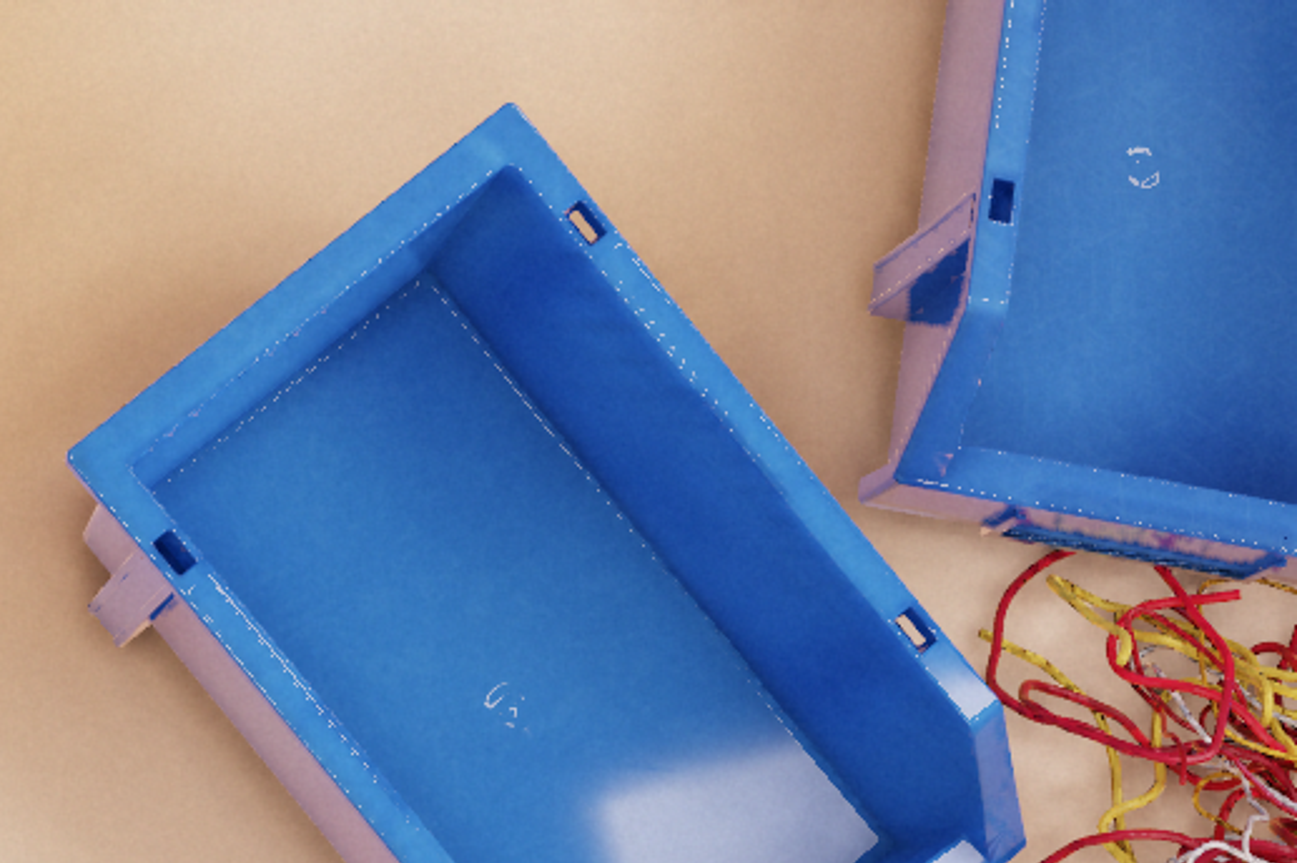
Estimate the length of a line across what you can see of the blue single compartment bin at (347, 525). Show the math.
True size ~ 16.8 cm
Edges: (326, 838), (799, 455)
Size in pixels = sqrt((799 - 326)**2 + (838 - 455)**2) = 609 px
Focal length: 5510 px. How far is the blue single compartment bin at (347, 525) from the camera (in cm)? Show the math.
Distance from the camera = focal length * true size / size in pixels = 5510 * 16.8 / 609 = 152.0 cm
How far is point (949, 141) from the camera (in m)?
1.55
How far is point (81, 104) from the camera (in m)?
1.53
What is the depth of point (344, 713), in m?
1.52
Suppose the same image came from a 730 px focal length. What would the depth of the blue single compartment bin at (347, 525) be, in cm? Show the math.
Distance from the camera = focal length * true size / size in pixels = 730 * 16.8 / 609 = 20.1 cm
